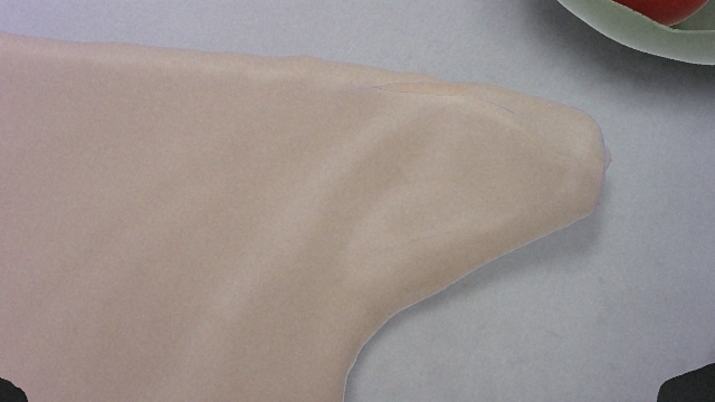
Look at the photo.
the point at (317, 17) left or right of hand ... left
remaining TCP advance to the point at (592, 241) (centimeters) ... 24.3
the point at (592, 241) sideways distance from gripper (centimeters) ... right by 11.3
